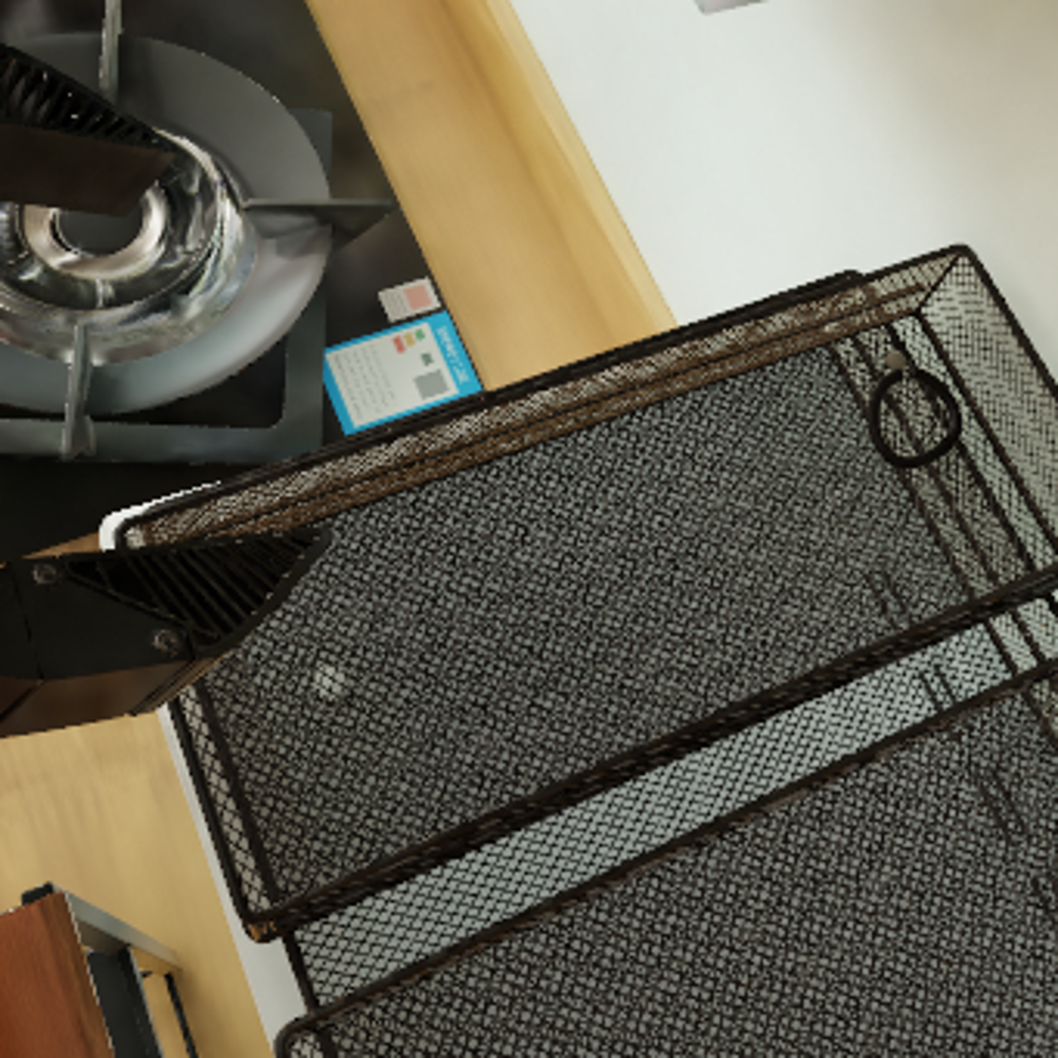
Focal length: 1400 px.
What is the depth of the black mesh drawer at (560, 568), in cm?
45.0
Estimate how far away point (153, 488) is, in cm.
71.9
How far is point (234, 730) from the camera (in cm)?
41.2
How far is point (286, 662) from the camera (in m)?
0.424
